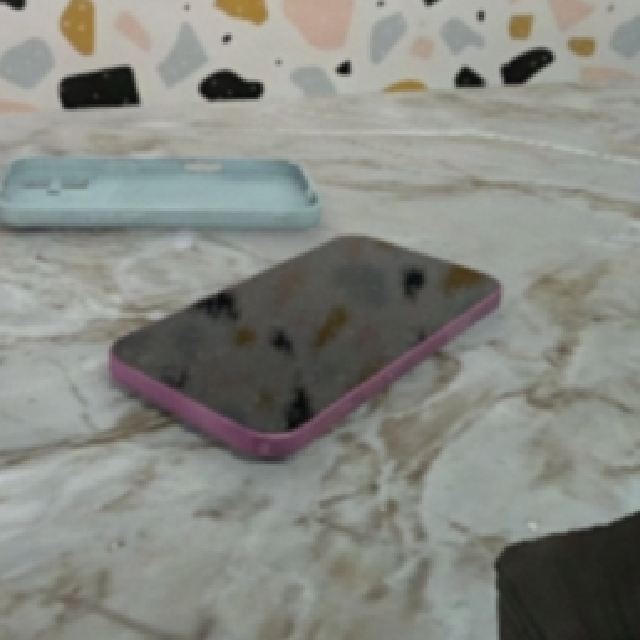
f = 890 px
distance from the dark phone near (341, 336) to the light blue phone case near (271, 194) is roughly 6.1 inches
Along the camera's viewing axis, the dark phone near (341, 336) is 11.7 inches out.
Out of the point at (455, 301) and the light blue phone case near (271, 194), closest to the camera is the point at (455, 301).
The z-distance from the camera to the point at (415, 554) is 8.9 inches.
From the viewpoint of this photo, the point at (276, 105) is 23.7 inches away.
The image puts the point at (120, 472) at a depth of 9.5 inches.
